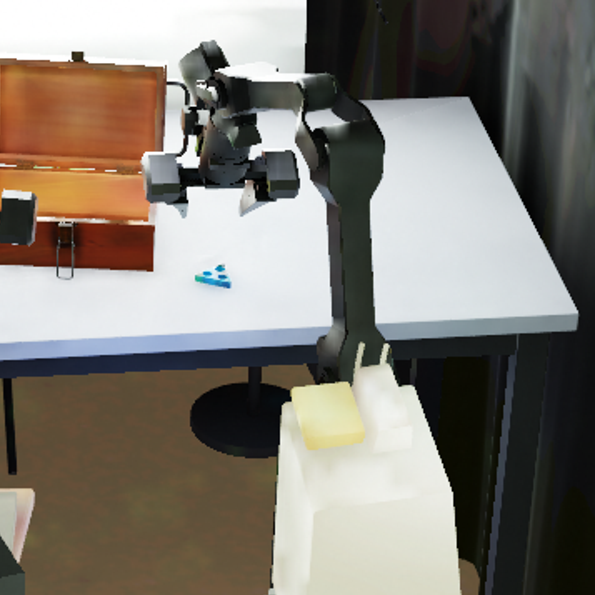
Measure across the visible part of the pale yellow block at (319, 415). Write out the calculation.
Actual size ~ 6.4 cm
Endpoints: (296, 419), (357, 411)
Apparent size = sqrt((357 - 296)**2 + (419 - 411)**2) = 62 px
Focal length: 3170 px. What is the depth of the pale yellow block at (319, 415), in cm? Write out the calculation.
Depth = focal length * actual size / apparent size = 3170 * 6.4 / 62 = 327.2 cm
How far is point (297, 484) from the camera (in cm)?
324.2
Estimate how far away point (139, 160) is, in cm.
404.7
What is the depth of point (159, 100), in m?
4.00
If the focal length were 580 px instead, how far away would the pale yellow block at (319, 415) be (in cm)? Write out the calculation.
Depth = focal length * actual size / apparent size = 580 * 6.4 / 62 = 59.9 cm
